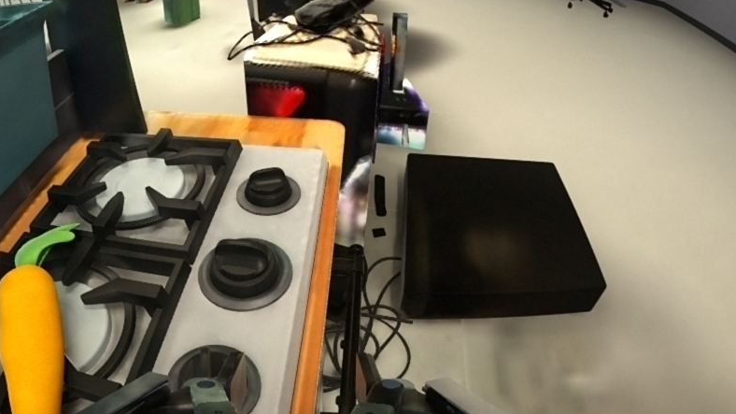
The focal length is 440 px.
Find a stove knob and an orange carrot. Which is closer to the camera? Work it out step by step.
Stove knob: pixel (258, 276), depth ≈ 25.0 cm
Orange carrot: pixel (25, 370), depth ≈ 15.2 cm
Depths: 15.2 < 25.0
Answer: orange carrot
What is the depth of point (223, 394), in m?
0.13
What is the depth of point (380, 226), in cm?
114.2
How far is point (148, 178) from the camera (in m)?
0.34
